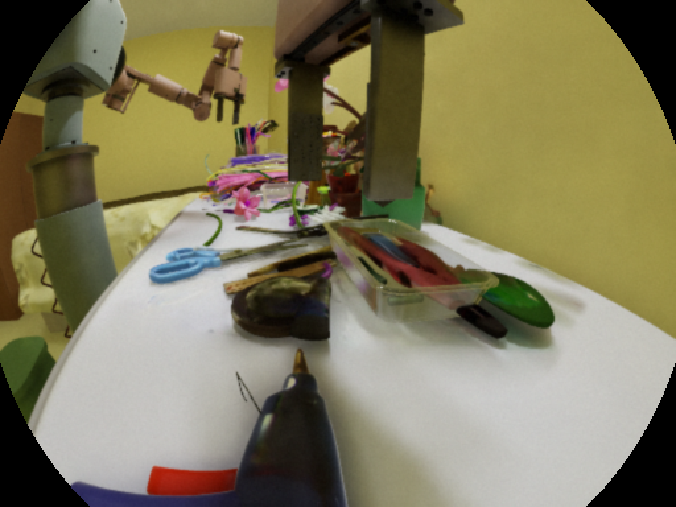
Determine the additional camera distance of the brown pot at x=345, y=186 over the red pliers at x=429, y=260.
approx. 24.2 centimeters
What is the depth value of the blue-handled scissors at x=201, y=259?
approx. 25.4 centimeters
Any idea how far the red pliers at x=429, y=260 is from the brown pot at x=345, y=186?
approx. 28.7 centimeters
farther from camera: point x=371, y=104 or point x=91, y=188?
point x=91, y=188
